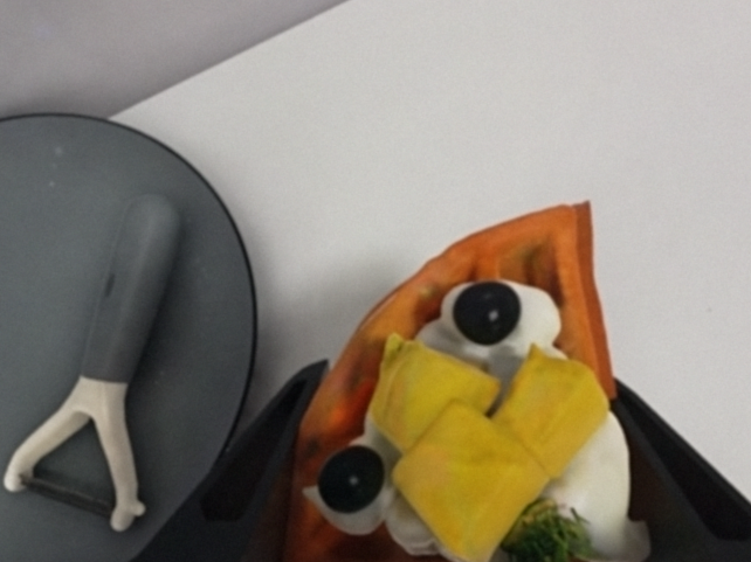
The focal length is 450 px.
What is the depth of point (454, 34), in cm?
24.1
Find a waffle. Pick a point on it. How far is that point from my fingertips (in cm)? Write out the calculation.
Where the fingertips would meet: pixel (456, 404), depth: about 11.8 cm
Waffle: pixel (440, 394), depth: about 7.2 cm
Forward = object depth - fingertip depth = 7.2 - 11.8 = -4.6 cm
Right of the fingertips: about -0.7 cm
Down from the fingertips: about -0.9 cm
Distance = sqrt(forward^2 + right^2 + down^2) = sqrt((-4.6)^2 + (-0.7)^2 + (-0.9)^2) = 4.7 cm
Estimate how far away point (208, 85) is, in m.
0.244
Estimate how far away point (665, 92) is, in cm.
22.7
